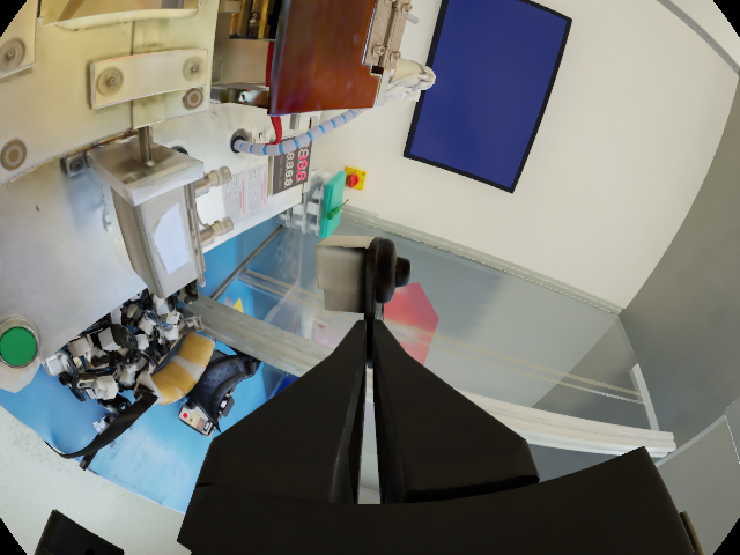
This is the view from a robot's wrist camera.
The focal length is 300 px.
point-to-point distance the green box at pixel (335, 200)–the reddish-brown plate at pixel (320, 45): 50 centimeters
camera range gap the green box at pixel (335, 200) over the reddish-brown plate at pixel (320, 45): 50 centimeters
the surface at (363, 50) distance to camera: 13 centimeters
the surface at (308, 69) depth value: 11 centimeters
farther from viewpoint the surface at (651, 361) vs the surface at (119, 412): the surface at (651, 361)
